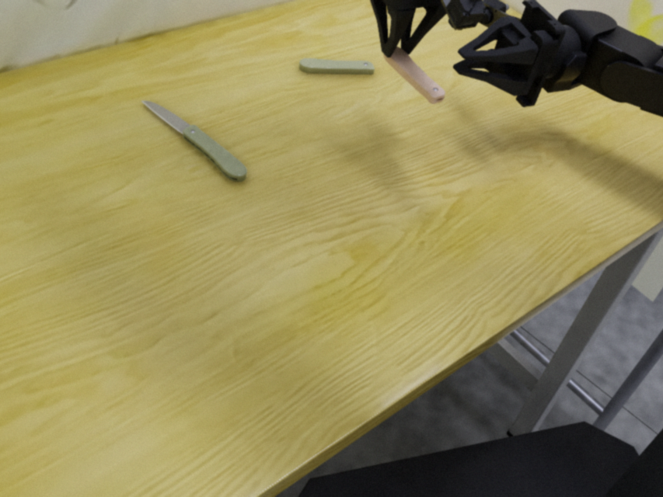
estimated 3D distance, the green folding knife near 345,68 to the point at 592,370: 102 cm
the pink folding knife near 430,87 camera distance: 78 cm
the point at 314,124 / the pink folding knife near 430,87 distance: 18 cm
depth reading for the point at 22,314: 66 cm
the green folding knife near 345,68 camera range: 99 cm
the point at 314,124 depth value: 91 cm
